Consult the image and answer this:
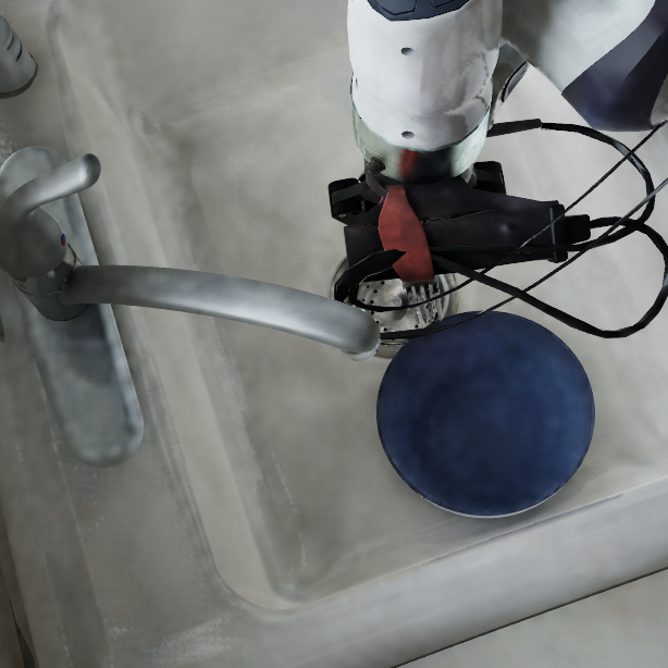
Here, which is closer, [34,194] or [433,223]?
[34,194]

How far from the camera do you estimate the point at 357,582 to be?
34.94 inches

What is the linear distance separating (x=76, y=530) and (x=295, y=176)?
1.403ft

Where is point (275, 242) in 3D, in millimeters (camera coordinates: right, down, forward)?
(-53, -84, 1029)

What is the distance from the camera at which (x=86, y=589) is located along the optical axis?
2.426 ft

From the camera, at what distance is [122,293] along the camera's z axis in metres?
0.71

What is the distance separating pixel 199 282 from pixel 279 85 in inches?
17.63

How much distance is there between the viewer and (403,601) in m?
0.71

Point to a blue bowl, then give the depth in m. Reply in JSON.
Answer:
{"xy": [505, 410], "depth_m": 0.945}

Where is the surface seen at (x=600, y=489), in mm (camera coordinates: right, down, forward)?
(213, 124, 907)

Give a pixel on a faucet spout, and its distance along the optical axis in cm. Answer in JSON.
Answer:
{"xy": [205, 287], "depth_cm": 66.4}

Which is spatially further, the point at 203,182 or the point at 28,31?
the point at 203,182

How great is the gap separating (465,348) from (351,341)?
343 millimetres

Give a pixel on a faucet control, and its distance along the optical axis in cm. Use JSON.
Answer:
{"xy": [40, 240], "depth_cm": 69.8}

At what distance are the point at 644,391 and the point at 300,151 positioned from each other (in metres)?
0.38

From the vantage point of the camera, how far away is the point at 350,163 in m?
1.05

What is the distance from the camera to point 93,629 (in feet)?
2.39

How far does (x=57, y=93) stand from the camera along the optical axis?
2.870 ft

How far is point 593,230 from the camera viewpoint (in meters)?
0.97

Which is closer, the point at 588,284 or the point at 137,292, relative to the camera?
the point at 137,292
